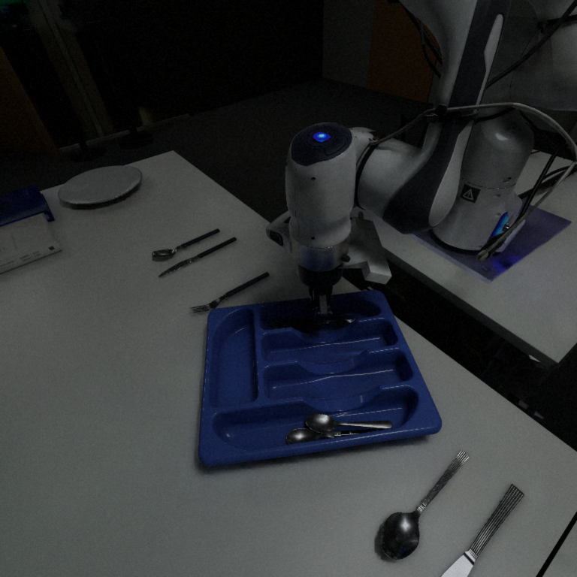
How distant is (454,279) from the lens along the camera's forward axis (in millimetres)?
700

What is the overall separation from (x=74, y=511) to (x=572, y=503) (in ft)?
2.19

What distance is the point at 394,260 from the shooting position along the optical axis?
30.50 inches

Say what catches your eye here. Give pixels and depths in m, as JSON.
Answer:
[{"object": "silver spoon", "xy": [406, 541], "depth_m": 0.405}, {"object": "blue cutlery tray", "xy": [276, 370], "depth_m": 0.548}, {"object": "ribbed knife", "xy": [467, 560], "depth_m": 0.390}, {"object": "black handled knife", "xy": [164, 273], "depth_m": 0.789}, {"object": "white book", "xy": [17, 241], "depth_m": 0.864}, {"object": "blue book", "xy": [13, 202], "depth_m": 1.010}]

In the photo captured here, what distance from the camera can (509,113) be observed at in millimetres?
587

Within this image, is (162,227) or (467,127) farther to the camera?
(162,227)

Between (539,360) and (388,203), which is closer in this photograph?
(388,203)

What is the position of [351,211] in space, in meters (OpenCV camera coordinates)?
(0.175, -0.212, 0.899)

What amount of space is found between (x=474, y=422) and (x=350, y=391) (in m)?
0.19

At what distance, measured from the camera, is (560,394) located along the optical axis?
1.28 meters

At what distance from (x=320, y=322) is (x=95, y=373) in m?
0.43

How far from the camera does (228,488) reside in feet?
1.51

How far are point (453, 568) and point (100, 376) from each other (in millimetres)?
604

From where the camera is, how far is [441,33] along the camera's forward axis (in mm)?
316

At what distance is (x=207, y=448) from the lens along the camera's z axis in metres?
0.45

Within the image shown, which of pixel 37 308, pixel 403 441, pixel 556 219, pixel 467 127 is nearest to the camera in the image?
pixel 467 127

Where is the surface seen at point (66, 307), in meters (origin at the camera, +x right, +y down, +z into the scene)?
(-0.495, 0.043, 0.729)

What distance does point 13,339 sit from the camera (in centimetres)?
67.0
